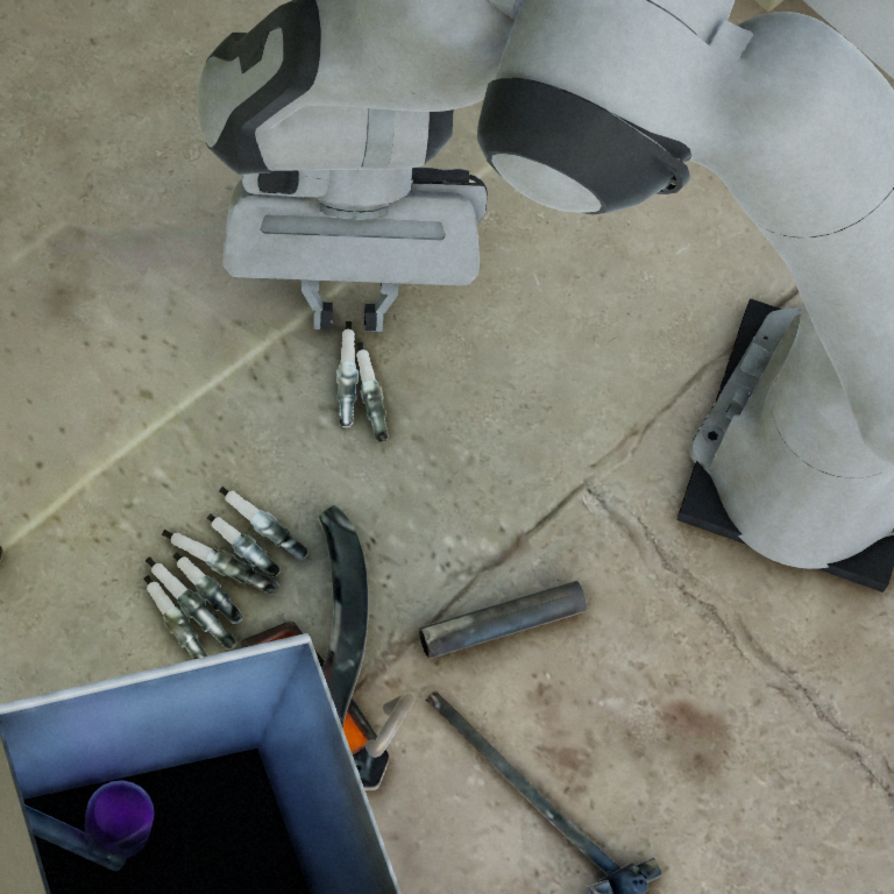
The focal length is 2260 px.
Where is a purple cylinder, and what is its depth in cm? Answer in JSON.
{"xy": [111, 839], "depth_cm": 145.3}
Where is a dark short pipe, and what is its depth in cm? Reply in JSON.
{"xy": [439, 644], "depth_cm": 169.4}
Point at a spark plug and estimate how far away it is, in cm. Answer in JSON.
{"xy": [345, 377], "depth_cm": 178.6}
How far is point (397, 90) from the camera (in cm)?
138.1
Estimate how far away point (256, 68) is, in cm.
149.4
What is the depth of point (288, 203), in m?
1.730
